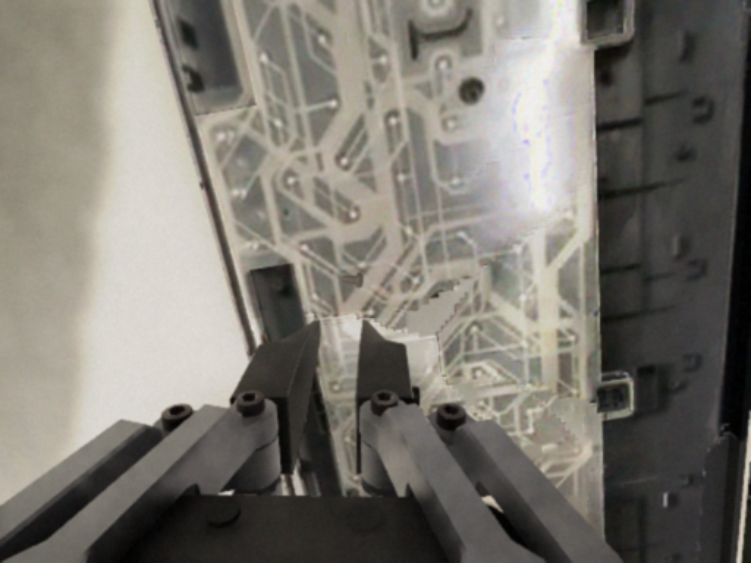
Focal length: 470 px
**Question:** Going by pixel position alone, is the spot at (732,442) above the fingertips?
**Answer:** No.

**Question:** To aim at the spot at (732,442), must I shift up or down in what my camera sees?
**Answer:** Going by the hand-eye camera, the hand must shift toward the spot at (732,442) down.

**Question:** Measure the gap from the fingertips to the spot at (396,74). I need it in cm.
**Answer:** The distance from the fingertips to the spot at (396,74) is 8.6 centimeters.

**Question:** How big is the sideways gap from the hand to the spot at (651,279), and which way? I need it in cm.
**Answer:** The sideways correction needed to align the end effector with the spot at (651,279) is 11.8 centimeters to the right.

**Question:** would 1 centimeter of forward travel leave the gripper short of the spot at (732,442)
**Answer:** Yes

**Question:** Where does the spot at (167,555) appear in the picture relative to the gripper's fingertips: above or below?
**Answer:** In the picture, the spot at (167,555) is below the gripper's fingertips.

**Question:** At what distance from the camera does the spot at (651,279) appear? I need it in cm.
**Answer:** In this image, the depth of the spot at (651,279) is roughly 18.2 centimeters.

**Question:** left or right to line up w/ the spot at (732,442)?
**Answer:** To grasp the spot at (732,442), the jaws have to slide right.

